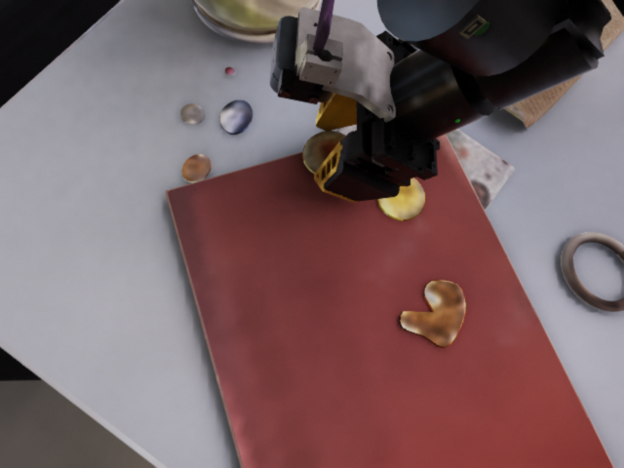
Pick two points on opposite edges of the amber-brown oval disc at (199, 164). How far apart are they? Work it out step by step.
Physical size ≈ 2.9 cm
Opposite edges: (185, 179), (207, 156)
Apparent size = √((207 − 185)² + (179 − 156)²) = 32 px
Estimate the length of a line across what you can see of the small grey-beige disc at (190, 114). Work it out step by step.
Physical size ≈ 2.2 cm
Opposite edges: (180, 114), (204, 114)
Apparent size = 204 − 180 = 24 px
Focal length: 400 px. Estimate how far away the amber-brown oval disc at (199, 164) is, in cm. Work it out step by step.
Distance = focal length × physical size / apparent size = 400 × 2.9 / 32 = 36.2 cm
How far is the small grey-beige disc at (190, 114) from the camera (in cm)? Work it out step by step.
Distance = focal length × physical size / apparent size = 400 × 2.2 / 24 = 36.7 cm
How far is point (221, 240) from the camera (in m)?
0.332
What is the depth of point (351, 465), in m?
0.286
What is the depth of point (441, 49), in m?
0.168
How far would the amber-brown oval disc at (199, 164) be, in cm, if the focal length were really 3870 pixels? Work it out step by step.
Distance = focal length × physical size / apparent size = 3870 × 2.9 / 32 = 350.7 cm
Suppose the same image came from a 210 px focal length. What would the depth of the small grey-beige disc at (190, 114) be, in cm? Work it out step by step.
Distance = focal length × physical size / apparent size = 210 × 2.2 / 24 = 19.3 cm
